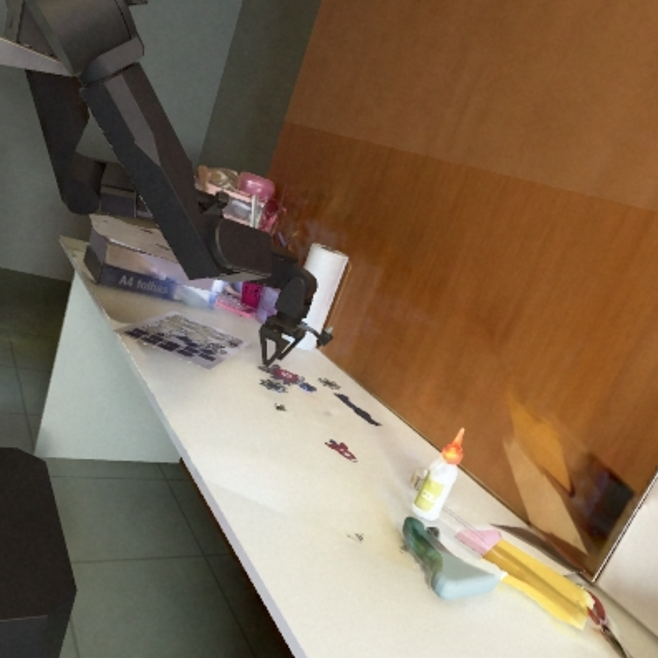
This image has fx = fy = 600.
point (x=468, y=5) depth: 138.8 cm
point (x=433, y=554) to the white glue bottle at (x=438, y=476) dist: 14.6 cm
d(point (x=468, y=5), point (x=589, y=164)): 55.4 cm
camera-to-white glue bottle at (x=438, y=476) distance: 87.2 cm
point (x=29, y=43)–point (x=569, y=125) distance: 88.2 cm
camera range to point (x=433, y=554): 74.8 cm
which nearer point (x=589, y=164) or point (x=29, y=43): Point (x=29, y=43)
